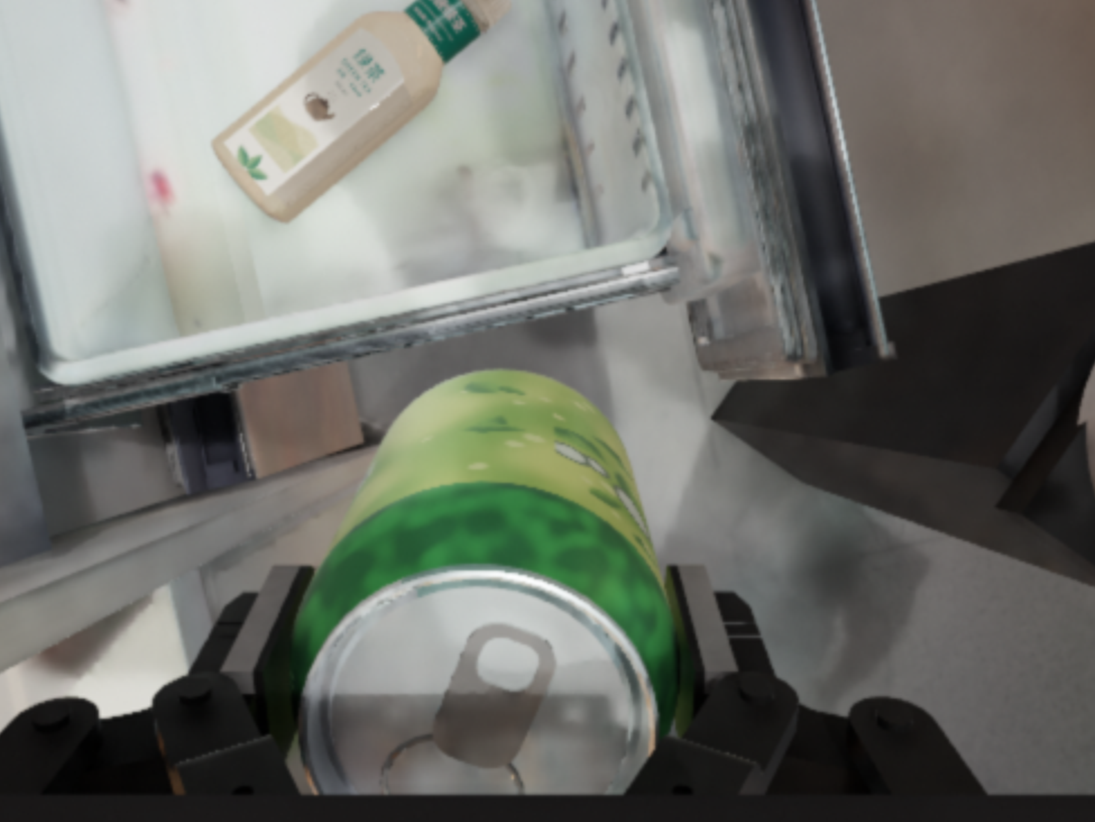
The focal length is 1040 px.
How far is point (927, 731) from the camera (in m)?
0.143
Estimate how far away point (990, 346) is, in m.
0.588
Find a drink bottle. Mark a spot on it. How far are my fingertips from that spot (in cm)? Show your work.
Where the fingertips would meet: pixel (490, 610), depth ≈ 19.6 cm
Drink bottle: pixel (308, 129), depth ≈ 61.6 cm
Forward = object depth - fingertip depth = 61.6 - 19.6 = 42.0 cm
Right of the fingertips ≈ -12.7 cm
Down from the fingertips ≈ -20.4 cm
Straight-line distance = sqrt(forward^2 + right^2 + down^2) = sqrt(42.0^2 + (-12.7)^2 + (-20.4)^2) = 48.4 cm
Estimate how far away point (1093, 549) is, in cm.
46.1
